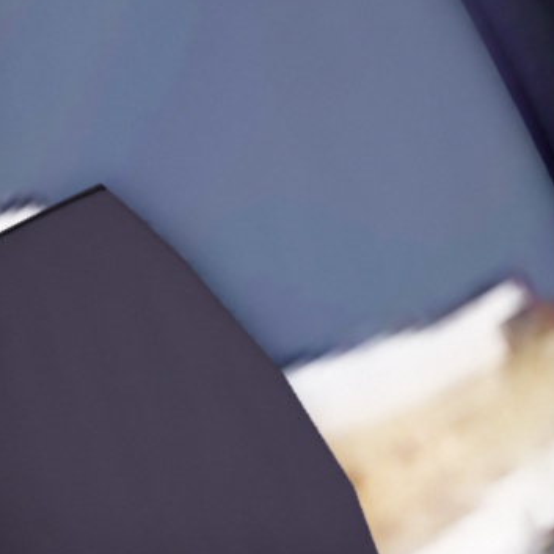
Prompt: I'd like the distance from the camera to the surface at 380,159. Give it in centimetres. Answer in a sentence.
Response: The photo places the surface at 380,159 at a depth of 11.2 centimeters.

Prompt: I'm checking: the surface at 135,77 further than 30 centimeters from the camera?
Response: No

Prompt: How far from the surface at 380,159 is the surface at 82,402? Give it in centimetres. Answer in a sentence.
Response: The Euclidean distance from the surface at 82,402 to the surface at 380,159 measures 8.0 centimeters.

Prompt: distance from camera to the surface at 82,402? Give it in centimetres. Answer in a sentence.
Response: Seen from the camera, the surface at 82,402 lies at a depth of 12.0 centimeters.

Prompt: Compute the depth of the surface at 21,127 in camera coordinates. Give it in centimetres. Answer in a sentence.
Response: In camera coordinates, the surface at 21,127 has a depth of 12.4 centimeters.

Prompt: Between the surface at 269,551 and the surface at 189,170, how far is it? Give it in centimetres. Answer in a sentence.
Response: The segment joining the surface at 189,170 and the surface at 269,551 has a length of 8.3 centimeters.

